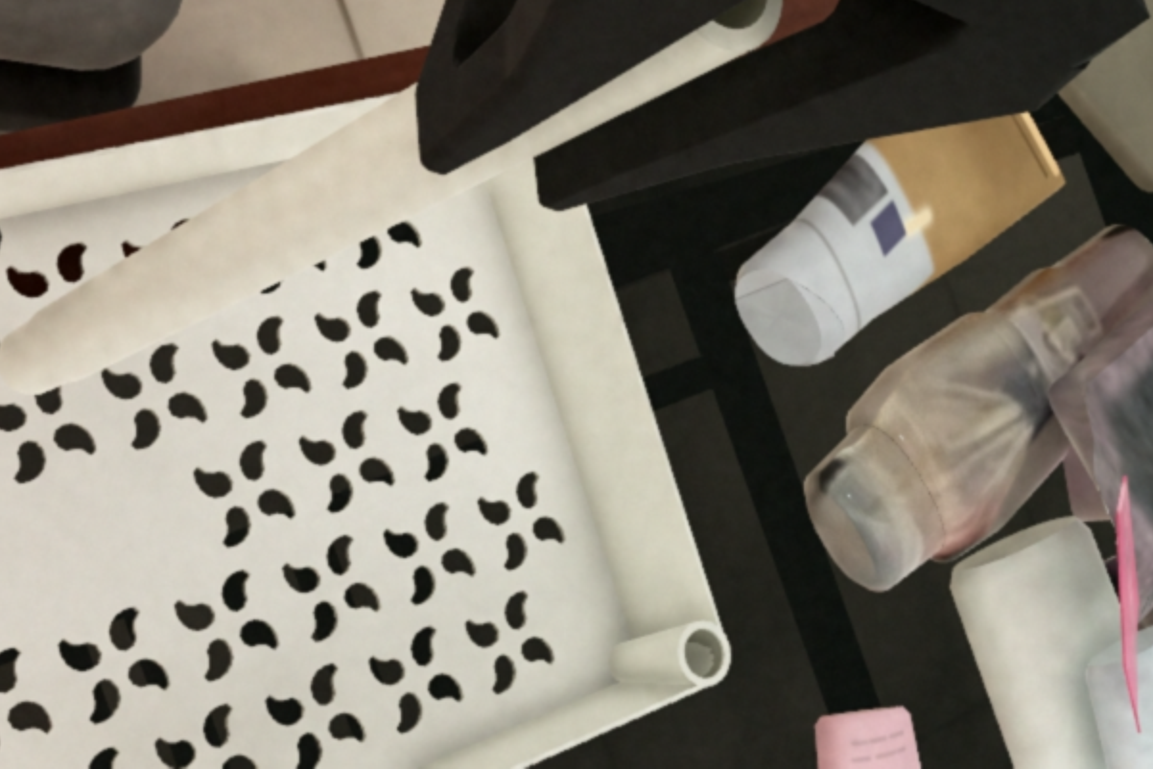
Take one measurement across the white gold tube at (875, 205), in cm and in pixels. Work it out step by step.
True size ≈ 5.2 cm
Endpoints: (845, 163), (931, 281)
Size in pixels = √((931 − 845)² + (281 − 163)²) = 146 px
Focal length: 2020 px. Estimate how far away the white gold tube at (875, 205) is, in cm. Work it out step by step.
Distance from the camera = focal length × true size / size in pixels = 2020 × 5.2 / 146 = 71.9 cm
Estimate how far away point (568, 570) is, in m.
0.610
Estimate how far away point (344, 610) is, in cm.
56.7
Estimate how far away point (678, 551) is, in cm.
59.3
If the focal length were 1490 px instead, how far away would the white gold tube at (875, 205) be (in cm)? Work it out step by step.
Distance from the camera = focal length × true size / size in pixels = 1490 × 5.2 / 146 = 53.1 cm
